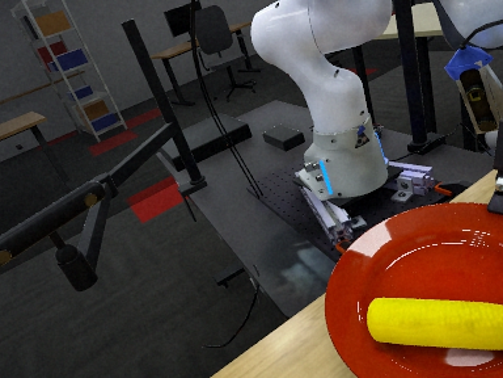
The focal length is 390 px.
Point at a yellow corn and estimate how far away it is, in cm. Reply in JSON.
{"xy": [410, 318], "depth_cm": 36.6}
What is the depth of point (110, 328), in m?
1.917
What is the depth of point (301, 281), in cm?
72.0
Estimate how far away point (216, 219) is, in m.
1.012
